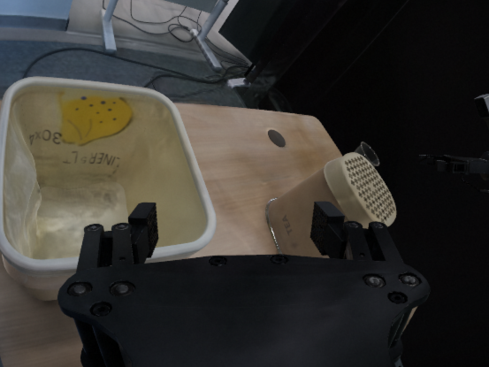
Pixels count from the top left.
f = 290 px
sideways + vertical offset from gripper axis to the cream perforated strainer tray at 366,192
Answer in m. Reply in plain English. Go 0.195 m to the right and 0.061 m down.
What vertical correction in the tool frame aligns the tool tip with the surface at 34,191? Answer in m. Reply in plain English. The up/down offset of the surface at 34,191 from the tool axis, in the tool frame, is 0.019 m down.
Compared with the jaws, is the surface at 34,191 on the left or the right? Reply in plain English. Easy: left.
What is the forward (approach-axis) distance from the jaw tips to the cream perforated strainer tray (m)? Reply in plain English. I'd say 0.223 m.
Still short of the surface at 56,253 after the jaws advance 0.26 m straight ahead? No
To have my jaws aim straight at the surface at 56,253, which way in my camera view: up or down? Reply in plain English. Nudge it down.
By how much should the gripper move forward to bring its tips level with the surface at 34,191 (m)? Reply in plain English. 0.097 m ahead.
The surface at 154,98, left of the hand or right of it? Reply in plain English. That's left.
